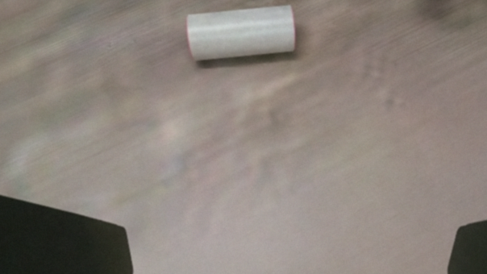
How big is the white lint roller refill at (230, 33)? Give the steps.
Physical size ≈ 9.9 cm
Edges: (188, 38), (294, 27)
Size in the image = √((294 - 188)² + (38 - 27)²) = 107 px
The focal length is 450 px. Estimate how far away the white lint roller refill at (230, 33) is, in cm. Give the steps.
Distance = focal length × physical size / size in the image = 450 × 9.9 / 107 = 41.6 cm
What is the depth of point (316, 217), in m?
0.392
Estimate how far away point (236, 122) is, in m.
0.425
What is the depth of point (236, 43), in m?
0.418
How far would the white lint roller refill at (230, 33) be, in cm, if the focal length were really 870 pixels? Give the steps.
Distance = focal length × physical size / size in the image = 870 × 9.9 / 107 = 80.5 cm
